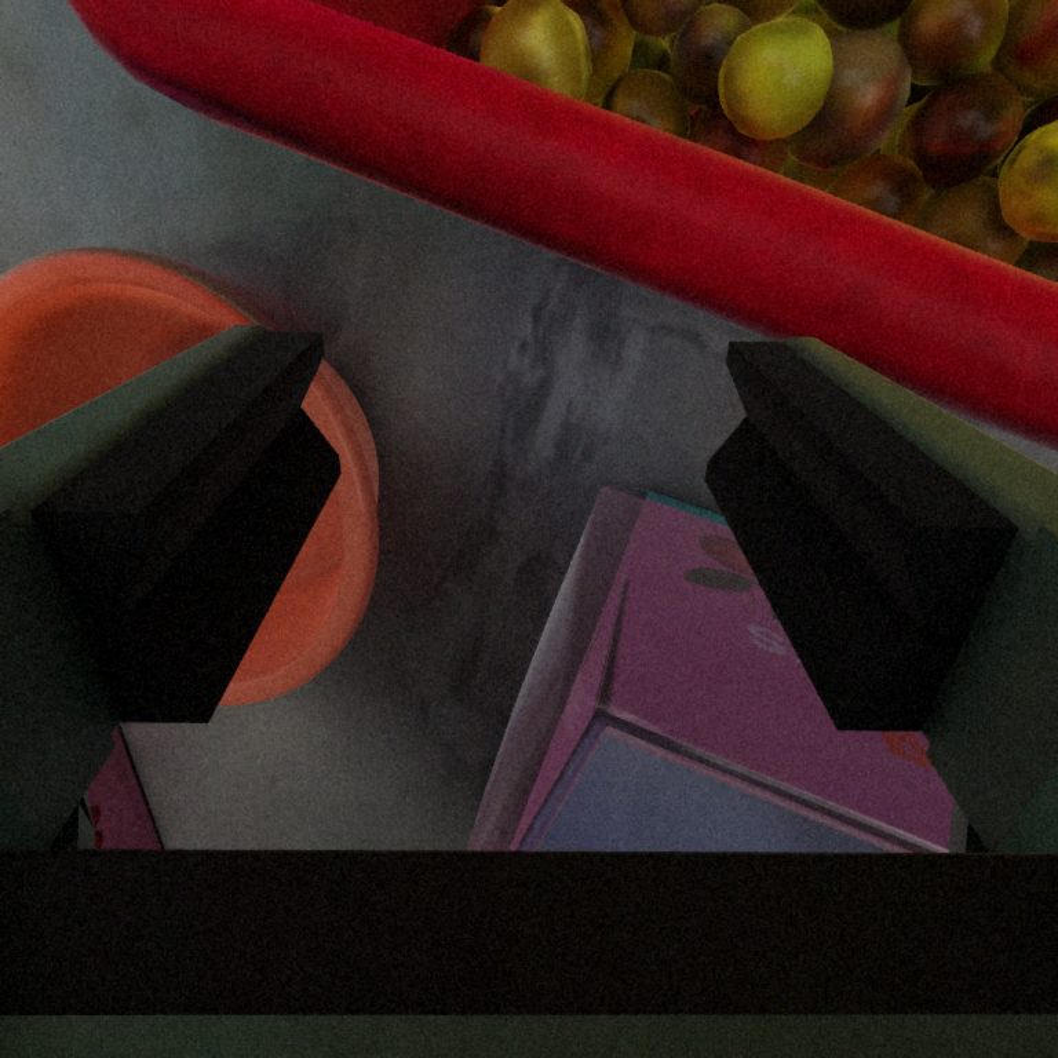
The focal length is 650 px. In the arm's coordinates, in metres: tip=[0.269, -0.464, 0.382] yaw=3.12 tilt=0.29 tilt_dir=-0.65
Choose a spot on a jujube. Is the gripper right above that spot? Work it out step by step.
Jujube: pixel (798, 55)
Where the gripper would land: (644, 305)
Gap right in the image ≈ 0.046 m
Gap up in the image ≈ 0.075 m
Image right, in the arm's axes = (cos(yaw), sin(yaw)) = (cos(3.12), sin(3.12)) = (-1.000, 0.022)
Image up, in the arm's axes = (-sin(yaw), cos(yaw)) = (-0.022, -1.000)
Move = gap right · image right + gap up · image up = 0.046 · (-1.000, 0.022) + 0.075 · (-0.022, -1.000) = (-0.048, -0.074) m
Goal = tip + move = (0.269, -0.464) + (-0.048, -0.074) = (0.221, -0.538) m
Length of the move = √((-0.048)² + (-0.074)²) = 0.088 m
Lined up (within 0.02 m)? 0.088 ≥ 0.02, so no
